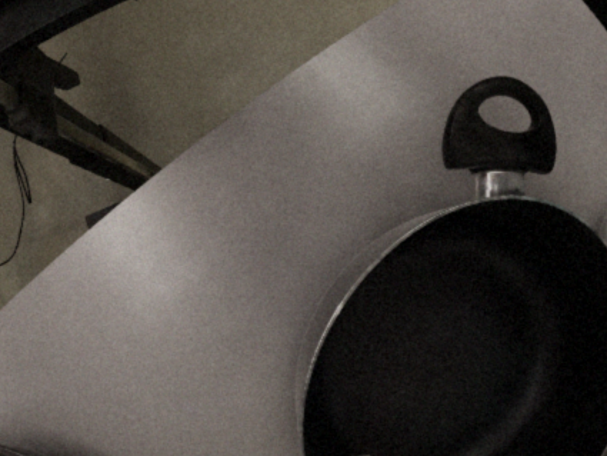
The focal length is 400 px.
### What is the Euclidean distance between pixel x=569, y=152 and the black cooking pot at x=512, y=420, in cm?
roughly 25.7 centimetres

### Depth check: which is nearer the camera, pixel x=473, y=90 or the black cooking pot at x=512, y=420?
The nearer one is pixel x=473, y=90.

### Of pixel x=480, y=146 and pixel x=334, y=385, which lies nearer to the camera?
Pixel x=480, y=146 is closer.

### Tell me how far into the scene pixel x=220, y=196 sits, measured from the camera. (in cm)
About 30.5 centimetres from the camera.

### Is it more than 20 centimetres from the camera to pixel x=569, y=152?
Yes.

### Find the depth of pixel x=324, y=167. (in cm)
Roughly 31.2 centimetres from the viewpoint.

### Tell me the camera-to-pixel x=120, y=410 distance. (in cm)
Depth: 28.9 centimetres.

